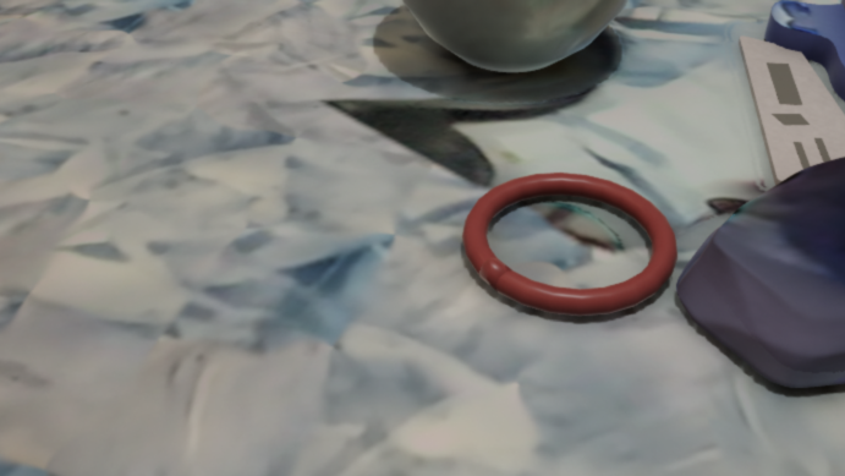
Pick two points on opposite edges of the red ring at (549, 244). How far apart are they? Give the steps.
Real size: about 6.7 cm
Edge pixels: (463, 244), (676, 244)
Size in the image = 676 - 463 = 213 px
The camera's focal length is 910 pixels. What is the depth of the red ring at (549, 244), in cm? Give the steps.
Distance from the camera = focal length * real size / size in the image = 910 * 6.7 / 213 = 28.6 cm
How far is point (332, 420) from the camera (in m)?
0.239
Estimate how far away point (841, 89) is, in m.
0.370
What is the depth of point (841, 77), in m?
0.369
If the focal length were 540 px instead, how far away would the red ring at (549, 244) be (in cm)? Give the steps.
Distance from the camera = focal length * real size / size in the image = 540 * 6.7 / 213 = 17.0 cm
